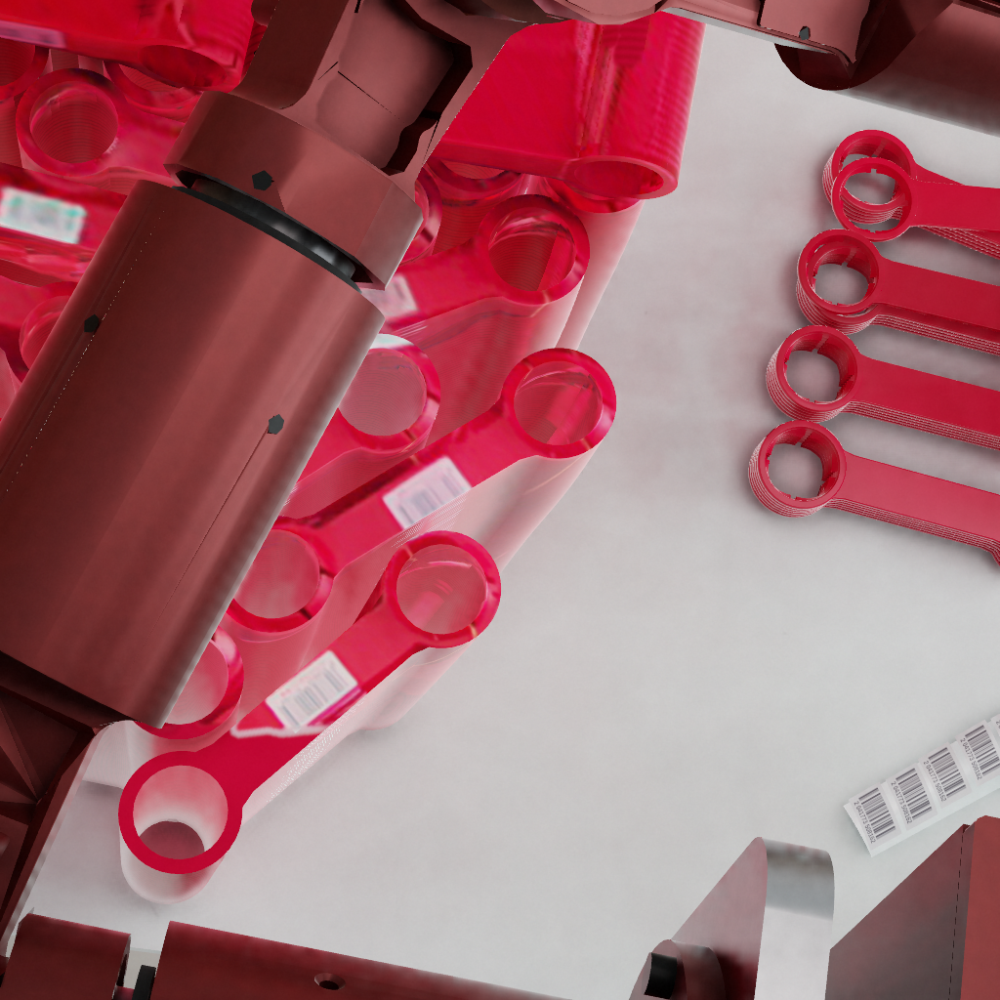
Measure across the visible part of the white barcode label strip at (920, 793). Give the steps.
Physical span ≈ 5.8 cm
Opposite edges: (857, 829), (969, 767)
Apparent span = √((969 − 857)² + (829 − 767)²) = 128 px
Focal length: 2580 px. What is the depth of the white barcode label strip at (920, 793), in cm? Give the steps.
Depth = focal length × physical span / apparent span = 2580 × 5.8 / 128 = 116.9 cm
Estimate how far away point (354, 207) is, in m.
0.643
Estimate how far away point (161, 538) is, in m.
0.628
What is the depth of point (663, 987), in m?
0.588
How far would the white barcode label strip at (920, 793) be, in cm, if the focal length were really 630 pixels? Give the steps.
Depth = focal length × physical span / apparent span = 630 × 5.8 / 128 = 28.5 cm
